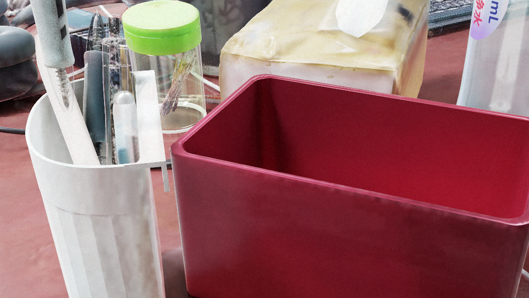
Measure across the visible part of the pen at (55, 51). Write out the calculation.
Actual size ≈ 1.0 cm
Edge pixels: (41, 54), (71, 49)
Apparent size = √((71 − 41)² + (54 − 49)²) = 30 px
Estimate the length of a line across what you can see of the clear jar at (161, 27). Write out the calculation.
Actual size ≈ 4.9 cm
Edge pixels: (123, 31), (200, 24)
Apparent size = √((200 − 123)² + (31 − 24)²) = 77 px
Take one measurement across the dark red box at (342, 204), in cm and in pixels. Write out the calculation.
Actual size ≈ 14.9 cm
Edge pixels: (171, 162), (526, 251)
Apparent size = √((526 − 171)² + (251 − 162)²) = 366 px
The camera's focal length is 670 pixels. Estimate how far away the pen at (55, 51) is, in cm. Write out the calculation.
Distance from the camera = focal length × actual size ÷ apparent size = 670 × 1.0 ÷ 30 = 22.3 cm
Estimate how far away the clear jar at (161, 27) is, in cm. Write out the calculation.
Distance from the camera = focal length × actual size ÷ apparent size = 670 × 4.9 ÷ 77 = 42.6 cm
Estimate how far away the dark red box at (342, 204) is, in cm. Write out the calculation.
Distance from the camera = focal length × actual size ÷ apparent size = 670 × 14.9 ÷ 366 = 27.3 cm
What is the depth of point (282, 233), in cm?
28.5
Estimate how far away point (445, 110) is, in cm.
32.9
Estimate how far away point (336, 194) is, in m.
0.265
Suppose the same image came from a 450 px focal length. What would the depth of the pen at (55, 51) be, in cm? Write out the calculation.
Distance from the camera = focal length × actual size ÷ apparent size = 450 × 1.0 ÷ 30 = 15.0 cm
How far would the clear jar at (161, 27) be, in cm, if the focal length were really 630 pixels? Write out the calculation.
Distance from the camera = focal length × actual size ÷ apparent size = 630 × 4.9 ÷ 77 = 40.1 cm
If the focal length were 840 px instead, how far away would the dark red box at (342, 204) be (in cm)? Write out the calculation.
Distance from the camera = focal length × actual size ÷ apparent size = 840 × 14.9 ÷ 366 = 34.2 cm
